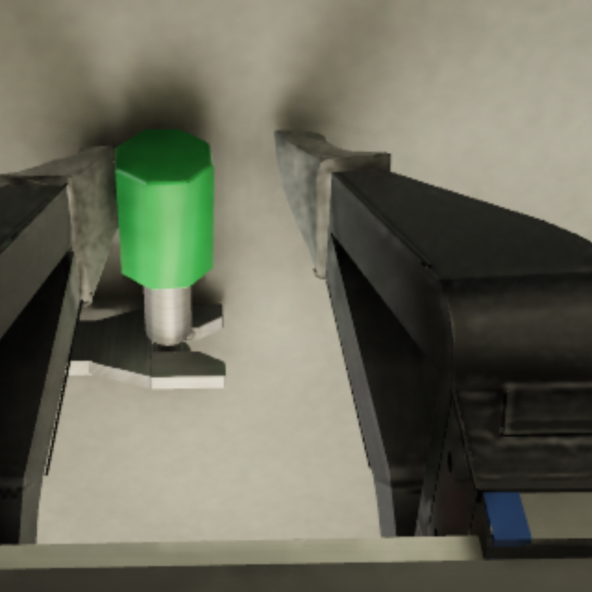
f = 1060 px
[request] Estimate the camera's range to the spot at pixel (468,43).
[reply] 16.6 cm
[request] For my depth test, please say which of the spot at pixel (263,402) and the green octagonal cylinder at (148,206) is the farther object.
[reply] The spot at pixel (263,402)
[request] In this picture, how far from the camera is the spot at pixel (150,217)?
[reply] 15.9 cm
